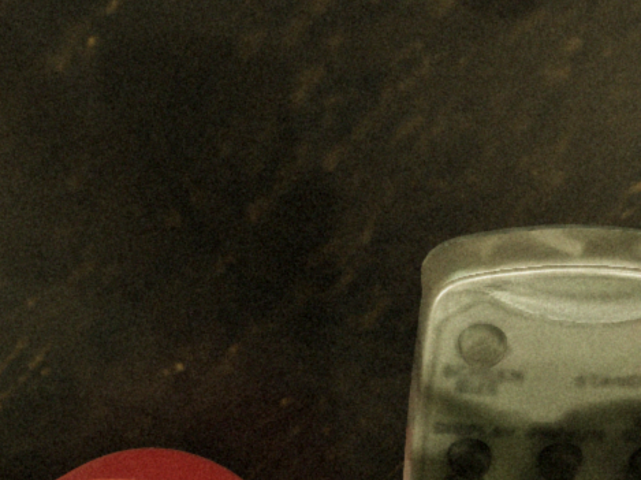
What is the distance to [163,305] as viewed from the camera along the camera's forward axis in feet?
0.930

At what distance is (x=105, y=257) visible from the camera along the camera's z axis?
28.1cm

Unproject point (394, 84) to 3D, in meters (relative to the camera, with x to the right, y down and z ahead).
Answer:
(0.021, -0.042, 0.263)

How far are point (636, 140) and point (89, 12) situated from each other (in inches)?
6.08

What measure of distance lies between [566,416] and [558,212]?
141mm

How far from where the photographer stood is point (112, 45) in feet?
0.871

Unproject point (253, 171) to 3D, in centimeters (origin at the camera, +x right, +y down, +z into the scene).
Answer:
(-1.9, -1.9, 27.1)

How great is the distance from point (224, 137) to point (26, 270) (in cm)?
7.4

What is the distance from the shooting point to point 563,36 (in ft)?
0.841

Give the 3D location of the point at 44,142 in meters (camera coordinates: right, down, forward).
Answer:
(-0.079, -0.027, 0.273)

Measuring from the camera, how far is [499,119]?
0.263 metres

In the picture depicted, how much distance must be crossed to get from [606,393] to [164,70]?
17.2 cm

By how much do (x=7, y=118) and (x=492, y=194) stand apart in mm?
140

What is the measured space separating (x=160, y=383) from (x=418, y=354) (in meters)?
0.169

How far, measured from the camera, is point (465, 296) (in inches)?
5.00

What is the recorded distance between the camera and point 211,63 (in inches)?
10.42

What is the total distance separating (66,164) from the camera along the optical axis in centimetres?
27.5

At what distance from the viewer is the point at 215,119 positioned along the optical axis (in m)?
0.268
